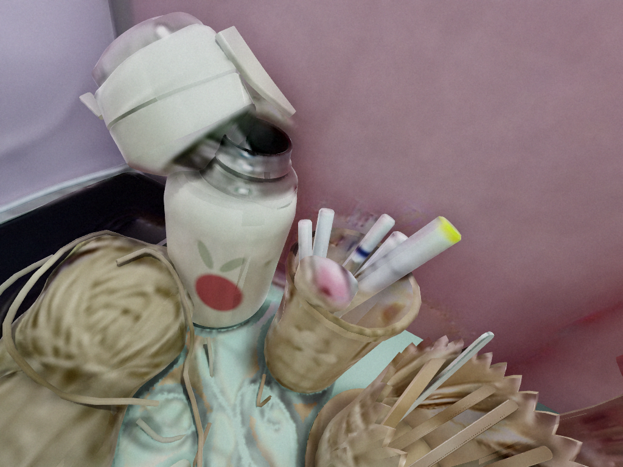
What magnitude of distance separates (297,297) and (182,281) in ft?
0.277

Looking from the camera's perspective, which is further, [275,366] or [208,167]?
[275,366]

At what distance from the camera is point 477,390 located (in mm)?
150

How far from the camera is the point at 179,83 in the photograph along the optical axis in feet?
0.374

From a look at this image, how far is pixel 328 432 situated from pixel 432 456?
0.191 ft

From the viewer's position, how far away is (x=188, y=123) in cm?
11.6

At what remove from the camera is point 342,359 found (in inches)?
5.77

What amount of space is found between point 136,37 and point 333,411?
0.245 meters

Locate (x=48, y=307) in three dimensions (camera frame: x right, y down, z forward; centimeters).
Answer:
(-12.8, 3.6, 12.7)

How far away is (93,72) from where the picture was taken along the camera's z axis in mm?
127

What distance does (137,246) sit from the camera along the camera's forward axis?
0.163 meters

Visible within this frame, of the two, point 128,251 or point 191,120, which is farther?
point 128,251

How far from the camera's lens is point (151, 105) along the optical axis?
0.367 feet

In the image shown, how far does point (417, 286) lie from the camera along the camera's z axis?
0.500ft

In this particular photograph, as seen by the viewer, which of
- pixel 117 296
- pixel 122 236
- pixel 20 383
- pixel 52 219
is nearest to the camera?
pixel 20 383

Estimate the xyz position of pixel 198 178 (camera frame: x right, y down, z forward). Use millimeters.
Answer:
(-62, -30, 143)

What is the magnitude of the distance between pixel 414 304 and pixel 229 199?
4.58 inches
